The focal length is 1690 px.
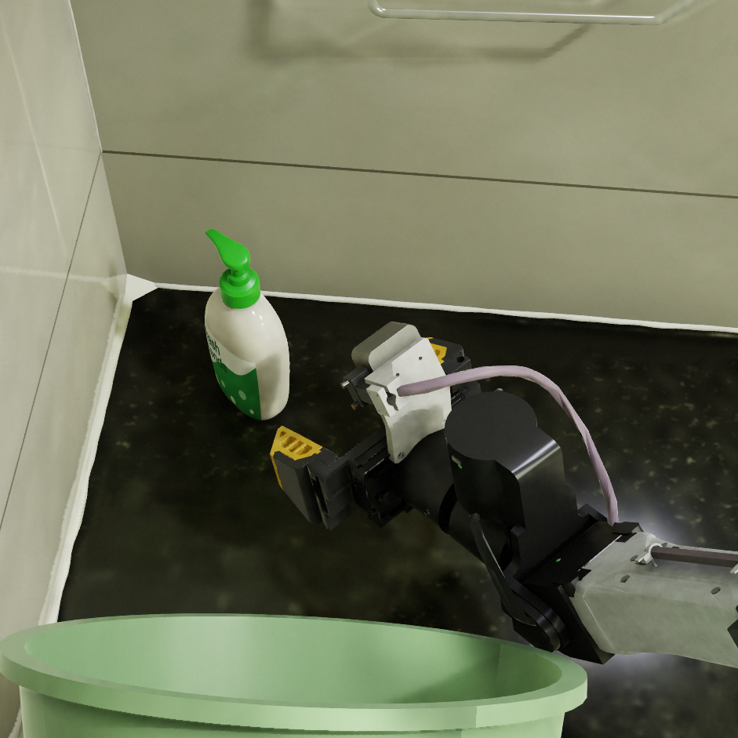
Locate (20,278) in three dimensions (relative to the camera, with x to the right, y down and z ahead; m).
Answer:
(-0.224, -0.059, 1.090)

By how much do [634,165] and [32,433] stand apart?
0.466 meters

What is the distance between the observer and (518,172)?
1241mm

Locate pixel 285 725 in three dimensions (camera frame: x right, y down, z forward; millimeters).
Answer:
(-37, 157, 746)

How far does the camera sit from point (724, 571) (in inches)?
35.70

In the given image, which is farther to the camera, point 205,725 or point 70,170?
point 70,170

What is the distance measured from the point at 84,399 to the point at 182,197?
0.567 ft

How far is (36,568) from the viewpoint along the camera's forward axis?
118.6 centimetres

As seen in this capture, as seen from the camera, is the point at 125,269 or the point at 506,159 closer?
the point at 506,159

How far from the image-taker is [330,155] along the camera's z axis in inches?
49.14

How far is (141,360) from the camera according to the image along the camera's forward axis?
53.54 inches

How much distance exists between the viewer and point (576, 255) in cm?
131.1

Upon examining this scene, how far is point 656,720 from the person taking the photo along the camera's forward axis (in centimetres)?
117.8

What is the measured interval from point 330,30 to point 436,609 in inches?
16.48

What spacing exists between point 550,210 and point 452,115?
122 mm

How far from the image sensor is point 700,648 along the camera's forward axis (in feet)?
3.050

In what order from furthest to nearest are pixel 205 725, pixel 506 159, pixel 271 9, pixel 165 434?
pixel 165 434 > pixel 506 159 > pixel 271 9 > pixel 205 725
